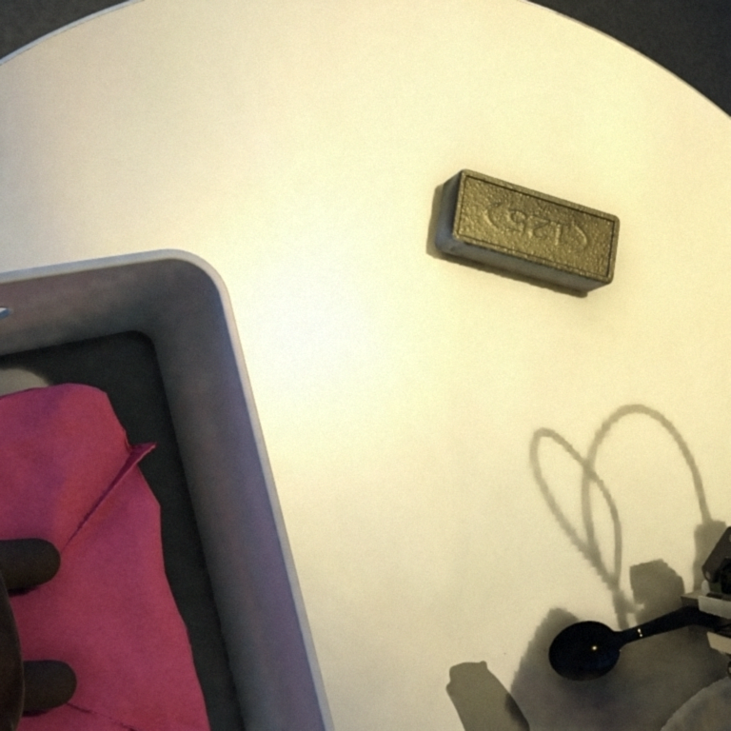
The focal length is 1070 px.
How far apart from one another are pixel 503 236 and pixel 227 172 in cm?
18.6

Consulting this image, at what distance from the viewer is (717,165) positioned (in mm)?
817

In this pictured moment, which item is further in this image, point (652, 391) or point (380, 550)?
point (652, 391)

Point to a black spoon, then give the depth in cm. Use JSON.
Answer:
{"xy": [590, 648], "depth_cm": 71.4}

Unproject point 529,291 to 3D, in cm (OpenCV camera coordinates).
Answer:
(11.5, -5.1, 74.4)

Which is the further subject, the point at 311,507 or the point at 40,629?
the point at 311,507

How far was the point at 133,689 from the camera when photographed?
0.532 m

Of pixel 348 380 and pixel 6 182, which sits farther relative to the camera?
pixel 348 380

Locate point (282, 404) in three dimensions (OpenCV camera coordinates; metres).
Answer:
(-0.052, 0.024, 0.669)

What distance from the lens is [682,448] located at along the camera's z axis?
770 mm

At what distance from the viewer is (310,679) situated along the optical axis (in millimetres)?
491

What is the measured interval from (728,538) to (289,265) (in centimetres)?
32.5

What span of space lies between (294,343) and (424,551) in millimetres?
158

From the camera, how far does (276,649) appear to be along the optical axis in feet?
1.748

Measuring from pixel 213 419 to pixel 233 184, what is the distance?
7.52 inches

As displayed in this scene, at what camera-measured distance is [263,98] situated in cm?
69.4

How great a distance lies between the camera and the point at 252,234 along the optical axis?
0.678 meters

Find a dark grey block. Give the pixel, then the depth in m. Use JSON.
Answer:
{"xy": [472, 217], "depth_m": 0.704}

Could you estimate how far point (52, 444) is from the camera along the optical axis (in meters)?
0.538
